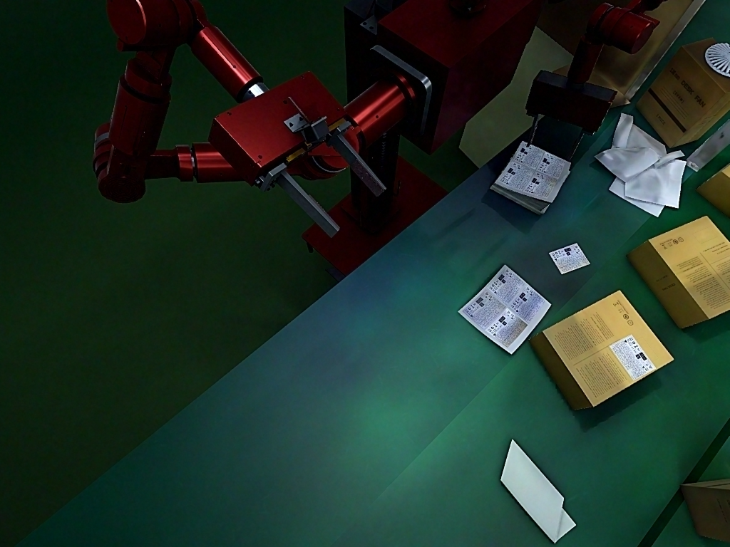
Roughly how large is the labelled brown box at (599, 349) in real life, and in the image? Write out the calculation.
Real size ≈ 22.7 cm
Edge pixels: (552, 378), (645, 323)
Size in pixels = √((645 − 552)² + (378 − 323)²) = 108 px
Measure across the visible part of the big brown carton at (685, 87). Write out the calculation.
Real size ≈ 20.4 cm
Edge pixels: (665, 66), (717, 121)
Size in pixels = √((717 − 665)² + (121 − 66)²) = 76 px
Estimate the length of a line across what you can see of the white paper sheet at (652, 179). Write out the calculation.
Real size ≈ 11.8 cm
Edge pixels: (635, 176), (680, 184)
Size in pixels = √((680 − 635)² + (184 − 176)²) = 46 px
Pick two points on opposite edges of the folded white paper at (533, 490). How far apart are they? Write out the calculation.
Real size ≈ 7.3 cm
Edge pixels: (519, 503), (547, 479)
Size in pixels = √((547 − 519)² + (503 − 479)²) = 37 px
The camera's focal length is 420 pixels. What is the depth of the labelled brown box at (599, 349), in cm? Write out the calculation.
Distance from the camera = focal length × real size / size in pixels = 420 × 22.7 / 108 = 88.3 cm
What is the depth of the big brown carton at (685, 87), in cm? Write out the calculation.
Distance from the camera = focal length × real size / size in pixels = 420 × 20.4 / 76 = 112.7 cm
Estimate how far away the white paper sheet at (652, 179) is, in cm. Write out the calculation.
Distance from the camera = focal length × real size / size in pixels = 420 × 11.8 / 46 = 107.7 cm
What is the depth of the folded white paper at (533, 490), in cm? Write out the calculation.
Distance from the camera = focal length × real size / size in pixels = 420 × 7.3 / 37 = 82.9 cm
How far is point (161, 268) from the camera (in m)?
1.867
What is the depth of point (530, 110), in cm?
95.5
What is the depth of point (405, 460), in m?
0.867
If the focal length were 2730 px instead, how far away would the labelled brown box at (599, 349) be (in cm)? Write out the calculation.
Distance from the camera = focal length × real size / size in pixels = 2730 × 22.7 / 108 = 573.8 cm
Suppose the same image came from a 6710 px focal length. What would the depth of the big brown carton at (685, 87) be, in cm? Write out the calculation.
Distance from the camera = focal length × real size / size in pixels = 6710 × 20.4 / 76 = 1801.1 cm
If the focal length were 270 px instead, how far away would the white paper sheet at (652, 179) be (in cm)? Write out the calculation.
Distance from the camera = focal length × real size / size in pixels = 270 × 11.8 / 46 = 69.3 cm
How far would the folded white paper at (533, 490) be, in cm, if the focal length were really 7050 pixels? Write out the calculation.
Distance from the camera = focal length × real size / size in pixels = 7050 × 7.3 / 37 = 1390.9 cm
